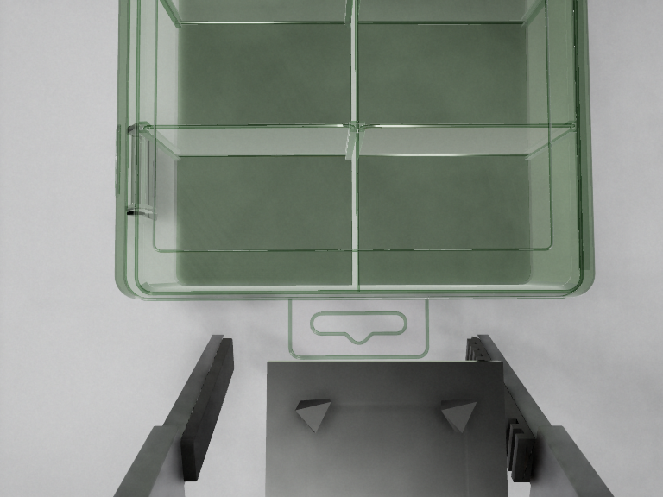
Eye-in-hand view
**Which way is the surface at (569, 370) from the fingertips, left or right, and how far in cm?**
right: 7.8

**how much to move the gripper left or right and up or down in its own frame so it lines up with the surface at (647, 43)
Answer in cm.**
right: 10.9, up: 9.7

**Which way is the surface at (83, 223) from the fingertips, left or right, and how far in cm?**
left: 9.4

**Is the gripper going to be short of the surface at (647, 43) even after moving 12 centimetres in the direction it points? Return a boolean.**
False

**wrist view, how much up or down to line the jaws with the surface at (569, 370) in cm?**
down: 1.4

